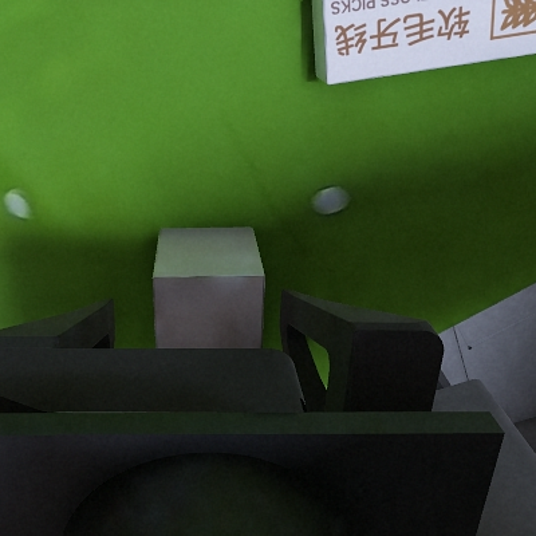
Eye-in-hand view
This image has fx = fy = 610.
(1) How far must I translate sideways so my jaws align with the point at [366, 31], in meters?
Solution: right: 0.050 m
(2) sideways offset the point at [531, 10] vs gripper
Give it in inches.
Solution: right: 3.9 in
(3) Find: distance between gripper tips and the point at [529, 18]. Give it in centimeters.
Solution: 13.6 cm
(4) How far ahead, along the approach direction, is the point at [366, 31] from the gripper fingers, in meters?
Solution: 0.010 m
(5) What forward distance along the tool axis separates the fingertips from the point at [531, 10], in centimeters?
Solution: 1.0 cm
